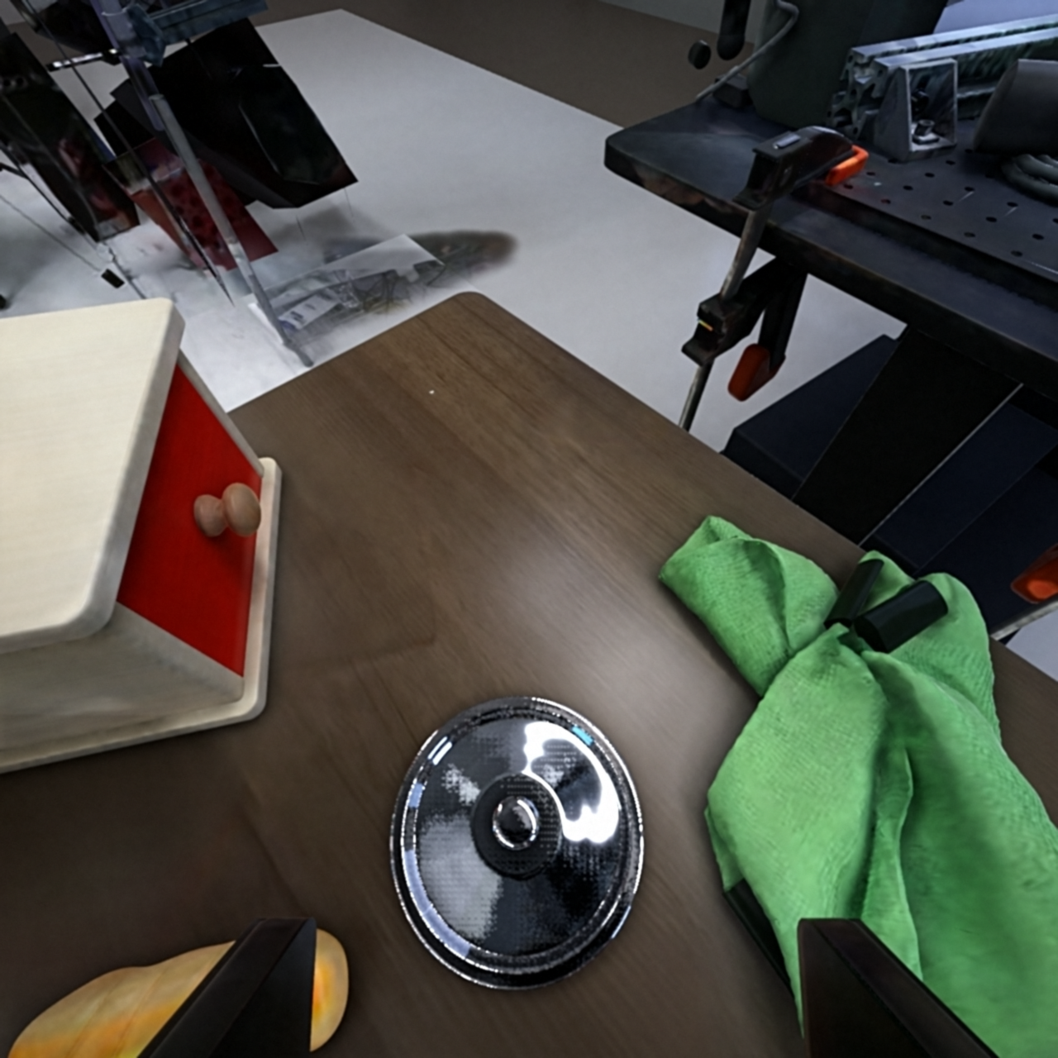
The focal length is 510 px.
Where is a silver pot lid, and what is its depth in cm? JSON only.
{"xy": [529, 814], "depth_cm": 19.1}
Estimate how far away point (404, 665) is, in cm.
23.7
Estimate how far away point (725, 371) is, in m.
1.40
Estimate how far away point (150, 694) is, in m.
0.20
